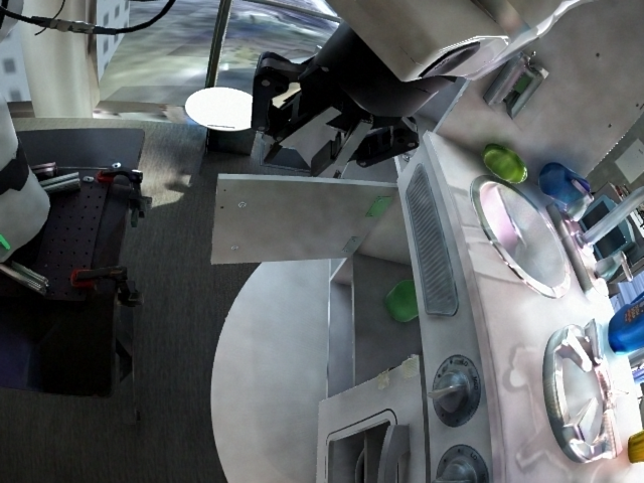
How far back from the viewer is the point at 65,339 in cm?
35.8

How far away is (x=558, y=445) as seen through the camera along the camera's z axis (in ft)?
0.519

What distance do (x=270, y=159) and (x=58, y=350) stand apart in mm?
433

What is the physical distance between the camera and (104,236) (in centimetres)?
47.6

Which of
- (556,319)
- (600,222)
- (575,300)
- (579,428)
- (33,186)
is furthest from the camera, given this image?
(33,186)

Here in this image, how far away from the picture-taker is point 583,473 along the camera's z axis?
146mm

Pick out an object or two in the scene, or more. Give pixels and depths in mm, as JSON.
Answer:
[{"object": "sink basin", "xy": [539, 245], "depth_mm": 344}, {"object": "side table", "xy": [225, 125], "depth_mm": 1540}]

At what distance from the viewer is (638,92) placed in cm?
24.4

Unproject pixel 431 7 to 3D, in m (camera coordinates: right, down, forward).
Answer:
(0.037, -0.080, 0.083)

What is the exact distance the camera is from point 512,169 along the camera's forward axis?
0.328m

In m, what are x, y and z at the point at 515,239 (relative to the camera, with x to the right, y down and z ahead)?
(0.256, -0.002, 0.365)

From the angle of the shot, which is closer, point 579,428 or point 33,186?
point 579,428

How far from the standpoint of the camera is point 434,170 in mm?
322

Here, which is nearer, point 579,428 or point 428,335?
point 579,428

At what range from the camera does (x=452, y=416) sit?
0.688ft

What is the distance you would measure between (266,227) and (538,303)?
338 millimetres

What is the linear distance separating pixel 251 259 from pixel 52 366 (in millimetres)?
368

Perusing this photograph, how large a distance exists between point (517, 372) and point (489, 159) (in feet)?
0.823
